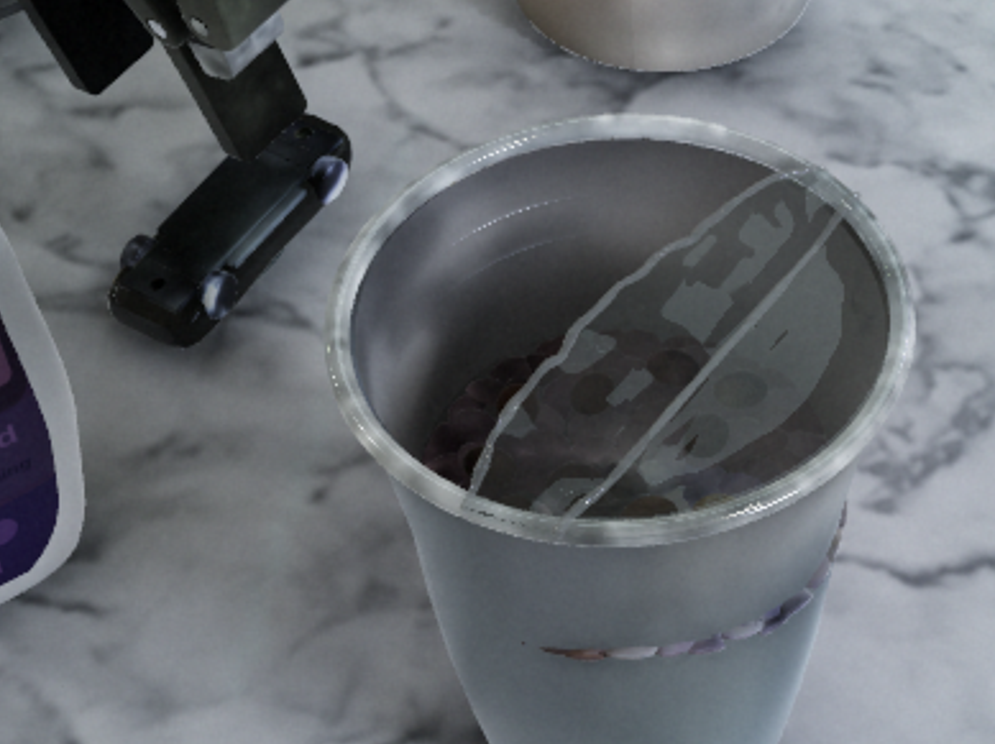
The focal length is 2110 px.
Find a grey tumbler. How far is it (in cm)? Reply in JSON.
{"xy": [671, 471], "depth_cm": 33.0}
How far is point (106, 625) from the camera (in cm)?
45.5
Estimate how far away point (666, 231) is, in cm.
39.8
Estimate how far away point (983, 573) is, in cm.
47.4
